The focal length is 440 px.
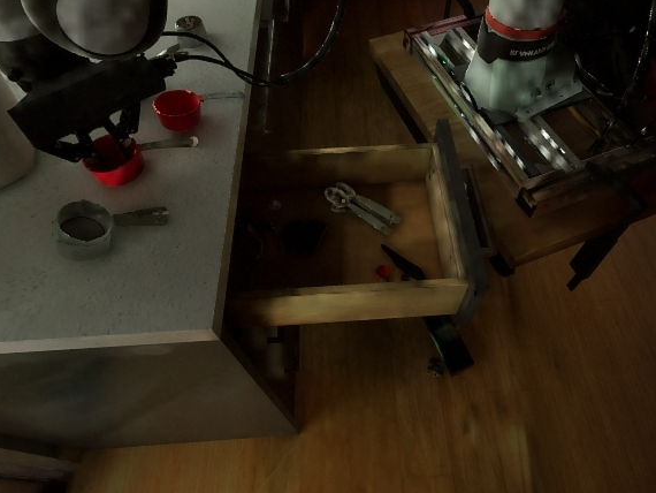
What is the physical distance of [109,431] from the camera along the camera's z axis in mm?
1121

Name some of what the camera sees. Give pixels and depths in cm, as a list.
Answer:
- small metal measuring cup (94, 227): 57.6 cm
- red measuring cup (172, 112): 69.9 cm
- open wooden drawer (444, 207): 65.9 cm

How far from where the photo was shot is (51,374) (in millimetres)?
712

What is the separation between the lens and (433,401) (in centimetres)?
132.2

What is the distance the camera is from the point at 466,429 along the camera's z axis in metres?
1.28

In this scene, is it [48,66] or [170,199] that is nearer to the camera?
[48,66]

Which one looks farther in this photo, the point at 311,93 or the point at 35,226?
the point at 311,93

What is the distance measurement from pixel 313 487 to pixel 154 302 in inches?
36.49

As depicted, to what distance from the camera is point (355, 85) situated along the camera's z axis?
206.7 centimetres

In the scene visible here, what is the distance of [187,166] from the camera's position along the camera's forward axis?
64.9 cm

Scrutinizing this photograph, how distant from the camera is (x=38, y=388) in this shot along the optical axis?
0.77 m

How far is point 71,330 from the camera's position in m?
0.53

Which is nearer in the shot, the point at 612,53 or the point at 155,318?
the point at 155,318

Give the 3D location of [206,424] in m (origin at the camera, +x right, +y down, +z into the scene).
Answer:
(-0.286, 0.422, 1.110)

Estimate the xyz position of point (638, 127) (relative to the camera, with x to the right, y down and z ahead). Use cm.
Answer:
(53.7, -20.6, 70.8)

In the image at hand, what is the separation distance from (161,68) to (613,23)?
71.1 cm

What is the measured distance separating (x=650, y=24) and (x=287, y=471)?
4.204 ft

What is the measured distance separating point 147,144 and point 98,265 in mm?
177
